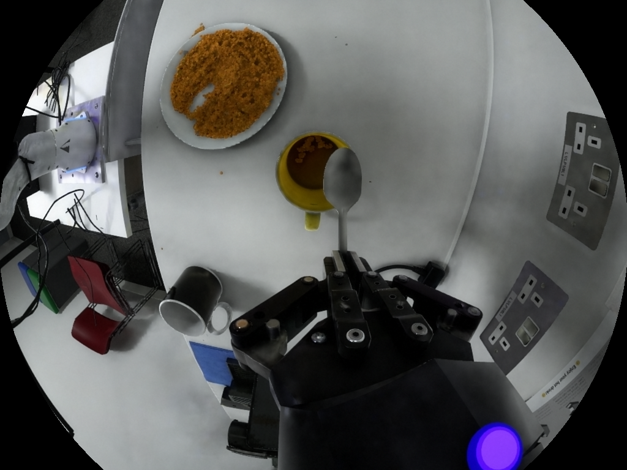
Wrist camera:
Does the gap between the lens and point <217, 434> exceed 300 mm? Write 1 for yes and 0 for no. 1
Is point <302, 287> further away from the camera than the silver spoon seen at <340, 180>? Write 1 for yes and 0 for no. 0
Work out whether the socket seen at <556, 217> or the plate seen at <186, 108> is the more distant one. My answer is the plate.
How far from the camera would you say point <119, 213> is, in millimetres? I'd estimate 451 mm.
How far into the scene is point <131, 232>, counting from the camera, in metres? About 0.503 m.
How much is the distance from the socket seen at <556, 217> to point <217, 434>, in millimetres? About 1421 mm, straight-line.
